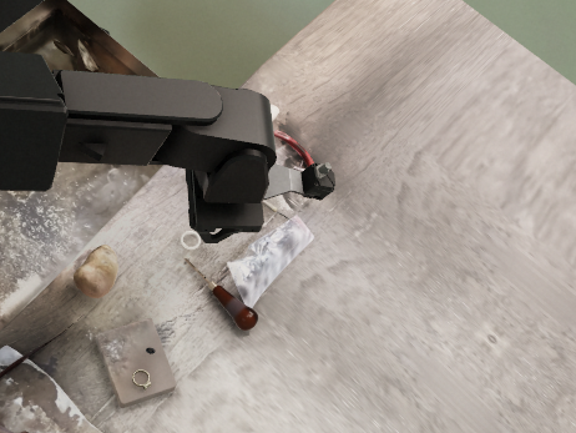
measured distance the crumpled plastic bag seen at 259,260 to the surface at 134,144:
0.31m
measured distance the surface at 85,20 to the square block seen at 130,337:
0.44m
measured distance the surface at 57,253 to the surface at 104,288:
0.16m
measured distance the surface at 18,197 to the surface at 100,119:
0.43m
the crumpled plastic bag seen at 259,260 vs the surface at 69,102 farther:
The crumpled plastic bag seen at 259,260
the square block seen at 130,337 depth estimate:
1.29m
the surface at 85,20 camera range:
1.54m
